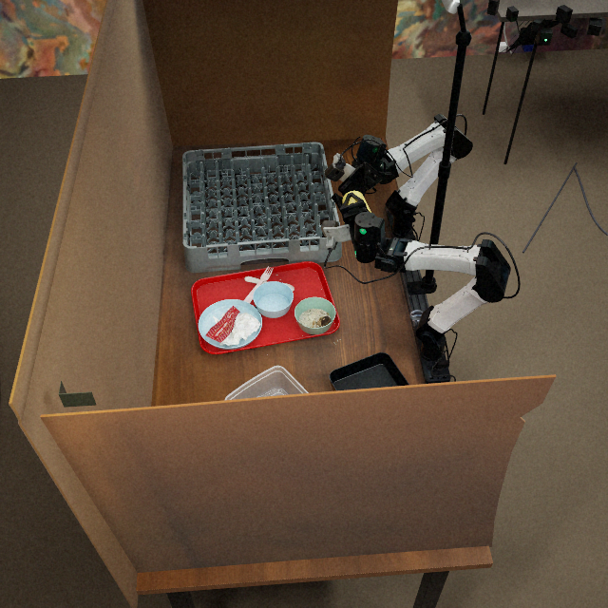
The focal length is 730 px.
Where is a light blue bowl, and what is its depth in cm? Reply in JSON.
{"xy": [264, 296], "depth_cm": 221.0}
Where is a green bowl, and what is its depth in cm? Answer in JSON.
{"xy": [304, 307], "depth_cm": 215.8}
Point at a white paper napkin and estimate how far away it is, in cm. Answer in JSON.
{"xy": [239, 331], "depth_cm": 208.3}
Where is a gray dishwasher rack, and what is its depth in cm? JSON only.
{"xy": [313, 157], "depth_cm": 260.3}
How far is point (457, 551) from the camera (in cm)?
169.5
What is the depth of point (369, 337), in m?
2.117
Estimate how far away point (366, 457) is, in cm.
130.5
